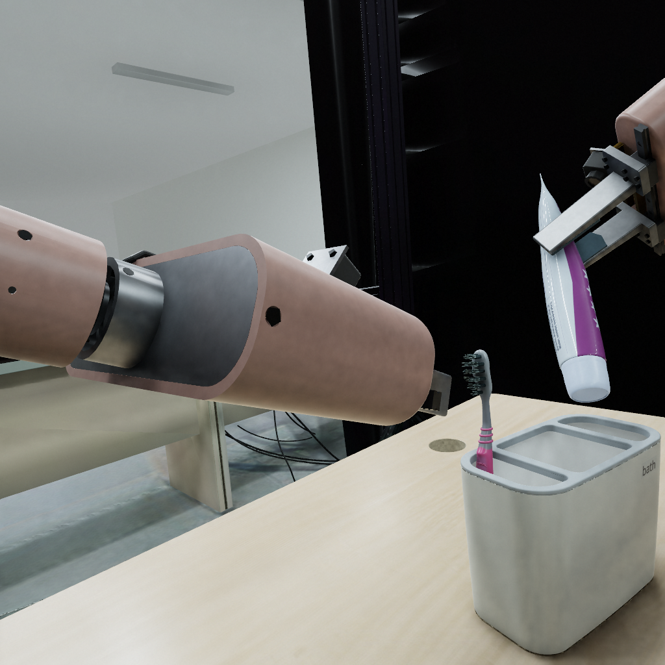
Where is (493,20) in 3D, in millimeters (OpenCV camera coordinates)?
(559, -1080, 1737)

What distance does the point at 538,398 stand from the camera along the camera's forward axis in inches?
70.70

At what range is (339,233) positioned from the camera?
1.700 m

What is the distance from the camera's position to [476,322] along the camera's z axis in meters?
1.942

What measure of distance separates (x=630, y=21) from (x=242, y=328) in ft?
6.011

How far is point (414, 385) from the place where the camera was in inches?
6.91

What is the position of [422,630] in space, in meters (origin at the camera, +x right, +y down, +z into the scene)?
(0.062, 0.205, 0.344)

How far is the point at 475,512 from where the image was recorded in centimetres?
33.3

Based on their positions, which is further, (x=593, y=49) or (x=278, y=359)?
(x=593, y=49)

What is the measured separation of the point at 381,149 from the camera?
5.100ft

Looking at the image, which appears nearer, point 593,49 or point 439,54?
point 593,49

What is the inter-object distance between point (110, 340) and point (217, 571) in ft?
1.119

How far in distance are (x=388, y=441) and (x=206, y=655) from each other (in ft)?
1.325

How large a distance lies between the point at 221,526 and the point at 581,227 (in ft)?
1.402

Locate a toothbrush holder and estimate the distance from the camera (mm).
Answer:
[562,504], 296 mm

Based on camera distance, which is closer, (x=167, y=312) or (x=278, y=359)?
(x=278, y=359)

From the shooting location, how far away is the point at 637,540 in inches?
13.75

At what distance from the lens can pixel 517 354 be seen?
1853 mm
